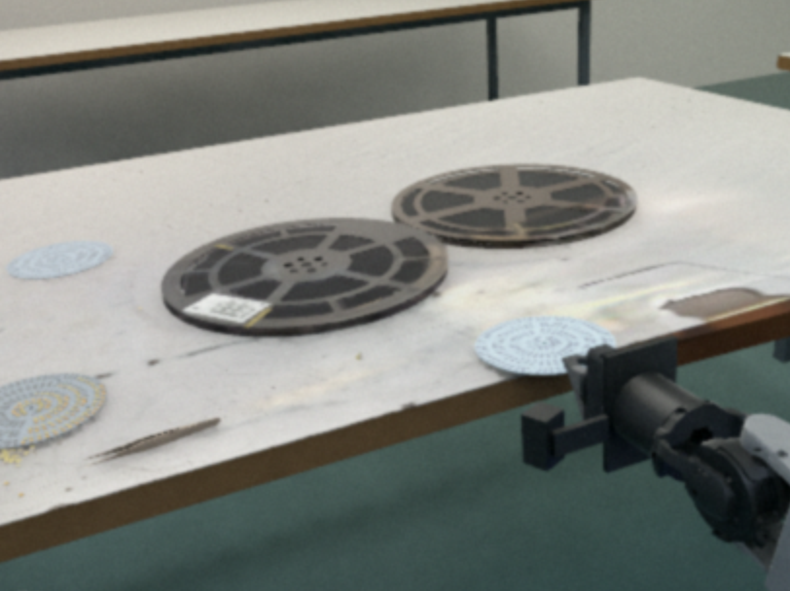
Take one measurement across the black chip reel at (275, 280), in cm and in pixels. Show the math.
Real size ≈ 31.9 cm
Edge pixels: (161, 295), (449, 259)
Size in pixels = √((449 - 161)² + (295 - 259)²) = 290 px
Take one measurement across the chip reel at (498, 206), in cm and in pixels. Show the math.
Real size ≈ 32.1 cm
Edge pixels: (391, 206), (635, 206)
Size in pixels = 635 - 391 = 244 px
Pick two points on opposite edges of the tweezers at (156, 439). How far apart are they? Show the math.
Real size ≈ 8.8 cm
Edge pixels: (111, 455), (219, 419)
Size in pixels = √((219 - 111)² + (455 - 419)²) = 114 px
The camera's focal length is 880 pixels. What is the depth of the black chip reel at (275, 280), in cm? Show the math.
Depth = focal length · real size / size in pixels = 880 · 31.9 / 290 = 96.8 cm
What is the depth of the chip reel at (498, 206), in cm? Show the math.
Depth = focal length · real size / size in pixels = 880 · 32.1 / 244 = 115.8 cm
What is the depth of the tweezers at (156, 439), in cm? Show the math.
Depth = focal length · real size / size in pixels = 880 · 8.8 / 114 = 67.9 cm
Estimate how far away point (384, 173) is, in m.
1.385
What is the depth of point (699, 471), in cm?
58.6
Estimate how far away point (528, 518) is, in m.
1.840
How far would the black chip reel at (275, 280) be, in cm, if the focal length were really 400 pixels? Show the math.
Depth = focal length · real size / size in pixels = 400 · 31.9 / 290 = 44.0 cm
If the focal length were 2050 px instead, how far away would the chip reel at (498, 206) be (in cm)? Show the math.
Depth = focal length · real size / size in pixels = 2050 · 32.1 / 244 = 269.7 cm
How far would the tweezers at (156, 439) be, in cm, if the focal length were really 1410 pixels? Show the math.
Depth = focal length · real size / size in pixels = 1410 · 8.8 / 114 = 108.8 cm
